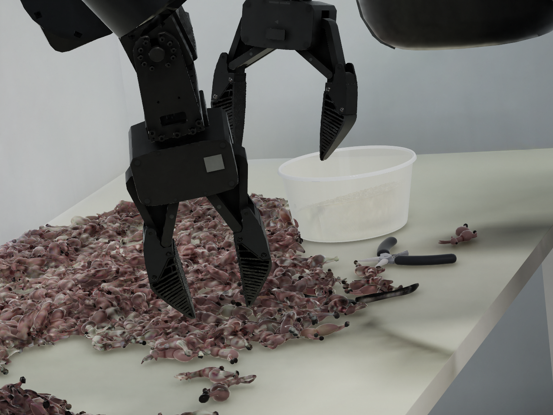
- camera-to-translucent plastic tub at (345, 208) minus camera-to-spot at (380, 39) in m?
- ~0.46 m.
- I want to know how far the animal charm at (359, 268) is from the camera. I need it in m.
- ~2.10 m.
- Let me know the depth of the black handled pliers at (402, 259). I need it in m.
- ~2.12 m.
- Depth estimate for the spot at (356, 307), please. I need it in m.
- ~1.99 m.
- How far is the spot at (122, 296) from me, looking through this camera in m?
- ~2.08 m.
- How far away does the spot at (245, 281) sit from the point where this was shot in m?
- ~1.76 m.
